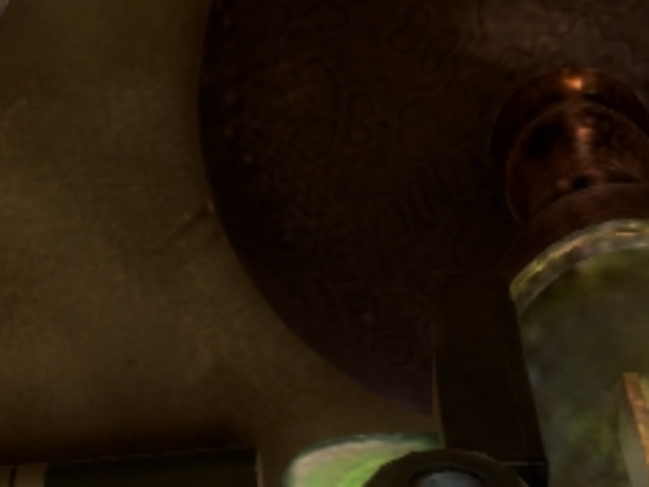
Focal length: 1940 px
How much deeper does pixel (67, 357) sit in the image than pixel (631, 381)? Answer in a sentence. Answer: The additional distance from the camera to pixel (67, 357), beyond pixel (631, 381), is 4.1 inches.
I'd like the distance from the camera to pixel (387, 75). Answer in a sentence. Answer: Measured from the camera, pixel (387, 75) is 9.4 inches away.
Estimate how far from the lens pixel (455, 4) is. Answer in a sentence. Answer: Relative to the camera, pixel (455, 4) sits at a depth of 9.3 inches.
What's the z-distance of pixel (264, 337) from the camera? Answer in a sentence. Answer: Along the camera's viewing axis, pixel (264, 337) is 10.5 inches out.
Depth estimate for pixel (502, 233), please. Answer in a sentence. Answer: Pixel (502, 233) has a depth from the camera of 9.6 inches.
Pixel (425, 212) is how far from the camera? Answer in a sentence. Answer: Measured from the camera, pixel (425, 212) is 9.6 inches away.
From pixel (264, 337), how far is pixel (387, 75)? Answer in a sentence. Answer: The segment joining pixel (264, 337) and pixel (387, 75) has a length of 1.9 inches.
